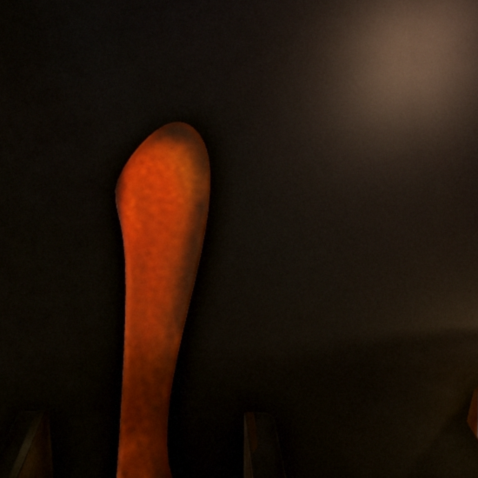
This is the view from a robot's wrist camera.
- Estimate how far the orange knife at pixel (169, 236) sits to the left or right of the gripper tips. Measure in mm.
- 4 mm to the right
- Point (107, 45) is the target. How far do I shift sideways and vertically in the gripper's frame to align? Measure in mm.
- 17 mm to the left / 89 mm up
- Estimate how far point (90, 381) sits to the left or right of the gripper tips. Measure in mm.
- 17 mm to the left
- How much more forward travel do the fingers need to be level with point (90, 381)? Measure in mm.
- 20 mm
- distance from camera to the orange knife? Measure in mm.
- 158 mm
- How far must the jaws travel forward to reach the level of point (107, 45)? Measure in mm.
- 75 mm
